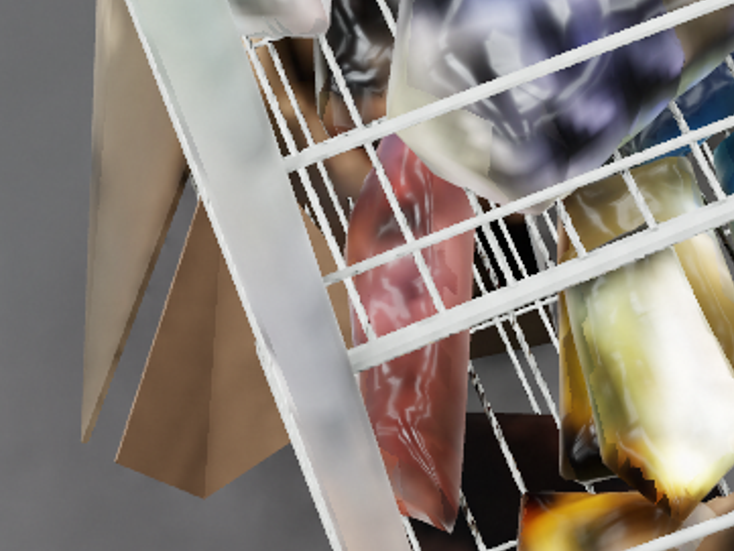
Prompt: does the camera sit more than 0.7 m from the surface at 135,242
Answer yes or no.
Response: yes

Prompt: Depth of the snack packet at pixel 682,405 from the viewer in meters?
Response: 1.08 m

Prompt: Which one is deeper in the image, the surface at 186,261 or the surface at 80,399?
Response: the surface at 80,399

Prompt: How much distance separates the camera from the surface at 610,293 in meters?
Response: 1.11 m

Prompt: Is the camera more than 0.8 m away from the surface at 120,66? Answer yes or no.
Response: yes

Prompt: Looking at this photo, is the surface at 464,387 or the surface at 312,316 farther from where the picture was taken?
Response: the surface at 464,387

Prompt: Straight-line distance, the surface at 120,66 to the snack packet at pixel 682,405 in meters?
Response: 0.53 m

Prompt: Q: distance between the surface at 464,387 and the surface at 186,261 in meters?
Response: 0.34 m

